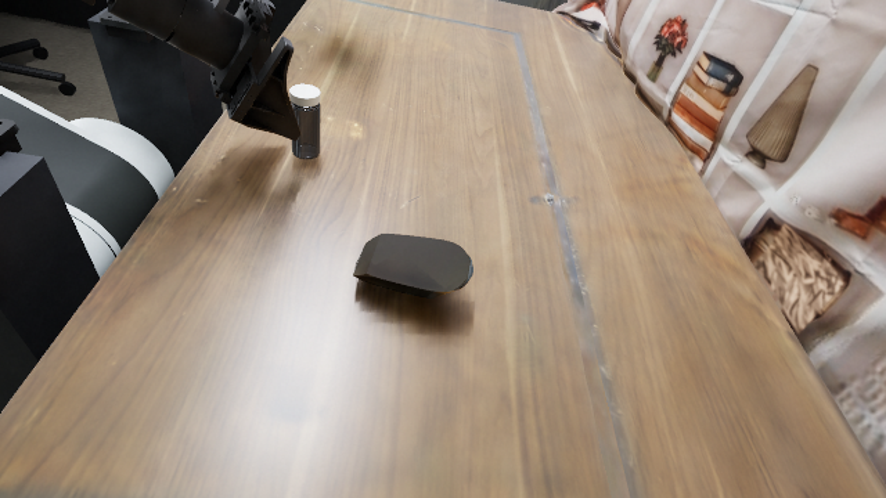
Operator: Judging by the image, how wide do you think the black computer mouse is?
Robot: about 0.062 m
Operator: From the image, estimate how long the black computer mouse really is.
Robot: about 0.114 m
